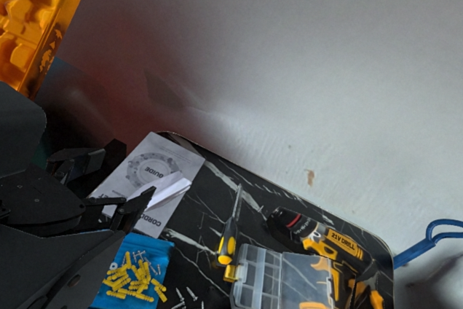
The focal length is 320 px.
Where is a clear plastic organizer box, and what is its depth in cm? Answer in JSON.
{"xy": [260, 280], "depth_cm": 46.7}
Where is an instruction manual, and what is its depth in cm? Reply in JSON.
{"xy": [167, 157], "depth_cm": 58.1}
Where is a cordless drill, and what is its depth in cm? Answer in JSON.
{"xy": [330, 246], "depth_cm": 51.9}
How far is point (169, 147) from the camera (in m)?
0.597
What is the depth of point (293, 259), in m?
0.499
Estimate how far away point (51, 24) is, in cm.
46.9
